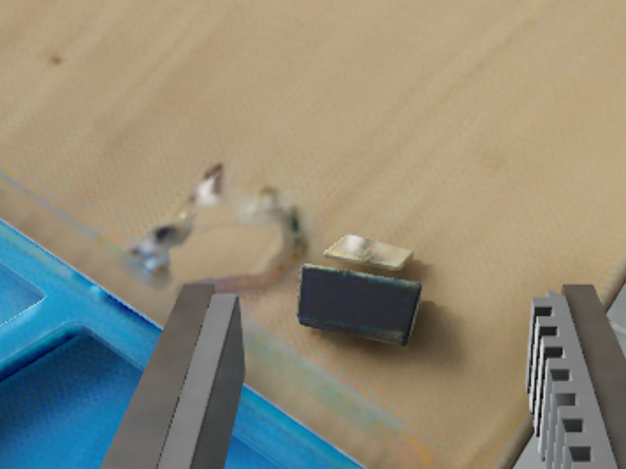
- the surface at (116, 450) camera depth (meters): 0.089
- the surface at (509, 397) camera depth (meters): 0.129
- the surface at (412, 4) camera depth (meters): 0.150
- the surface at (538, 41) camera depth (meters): 0.147
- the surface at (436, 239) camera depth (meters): 0.137
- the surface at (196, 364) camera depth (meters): 0.101
